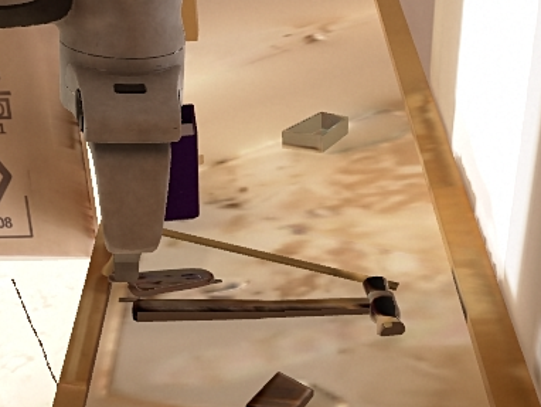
**Guess how far the hammer at (x=377, y=295) is from the lens. Measure in centimetres. Round it. Answer in JSON.**
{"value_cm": 87}

**Tell me the distance from the viewpoint to the small grey box at (x=326, y=132). Measure in centimetres. Round it. Answer in JSON.**
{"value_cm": 113}

**How far away does the point at (x=3, y=220) sit from the point where this was shot? Measure in centimetres. Round it. Answer in JSON.**
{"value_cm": 113}

**how far away is the small dark brown block at (x=279, y=400) from the camera in this shot
Measure in centimetres. Round it. Answer in JSON.**
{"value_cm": 76}

